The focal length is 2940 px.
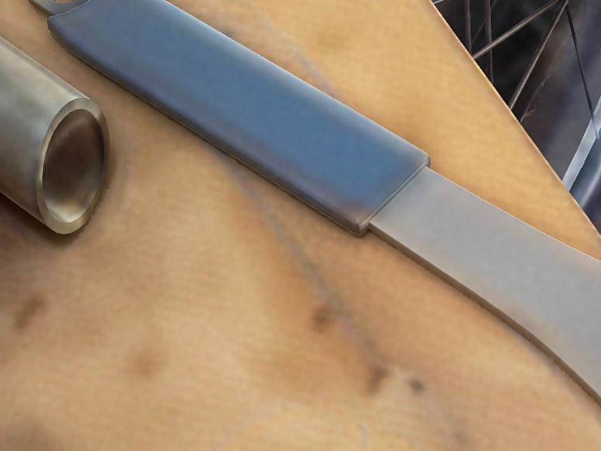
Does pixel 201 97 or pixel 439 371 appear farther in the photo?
pixel 201 97

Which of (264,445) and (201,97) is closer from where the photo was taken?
(264,445)

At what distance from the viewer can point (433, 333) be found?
0.540 meters

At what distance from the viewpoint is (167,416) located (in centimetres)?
53.3

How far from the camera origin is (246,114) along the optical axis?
566 mm

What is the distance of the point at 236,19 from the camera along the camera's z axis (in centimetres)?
58.7

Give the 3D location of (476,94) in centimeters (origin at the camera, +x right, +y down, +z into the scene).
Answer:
(3.4, -2.5, 57.2)

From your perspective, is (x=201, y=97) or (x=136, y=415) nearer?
(x=136, y=415)

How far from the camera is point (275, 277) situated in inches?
21.63

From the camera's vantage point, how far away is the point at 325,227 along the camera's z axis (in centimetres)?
55.5

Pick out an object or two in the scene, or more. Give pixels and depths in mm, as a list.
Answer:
- metal pipe (48, 119): 543 mm

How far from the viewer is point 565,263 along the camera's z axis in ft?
1.782

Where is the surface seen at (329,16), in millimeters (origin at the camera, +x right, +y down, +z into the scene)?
(6, -42, 586)

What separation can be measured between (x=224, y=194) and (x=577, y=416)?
83 mm

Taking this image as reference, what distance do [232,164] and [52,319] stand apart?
0.048 meters

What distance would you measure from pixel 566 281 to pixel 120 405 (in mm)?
85

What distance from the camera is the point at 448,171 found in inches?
22.10

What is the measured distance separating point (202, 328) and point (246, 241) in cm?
2.1
